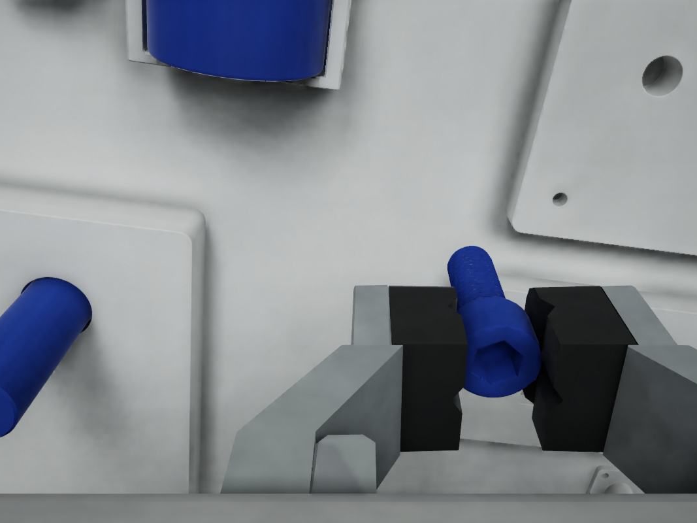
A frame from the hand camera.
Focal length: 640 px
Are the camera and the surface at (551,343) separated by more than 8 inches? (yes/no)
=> No.
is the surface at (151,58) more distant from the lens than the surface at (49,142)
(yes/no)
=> No.
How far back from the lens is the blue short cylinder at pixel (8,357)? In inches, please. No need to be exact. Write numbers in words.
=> Five inches.
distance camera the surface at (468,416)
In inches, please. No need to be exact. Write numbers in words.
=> Seven inches.
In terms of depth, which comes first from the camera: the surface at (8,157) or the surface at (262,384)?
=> The surface at (8,157).
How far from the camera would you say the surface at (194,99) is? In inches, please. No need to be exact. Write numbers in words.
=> Six inches.
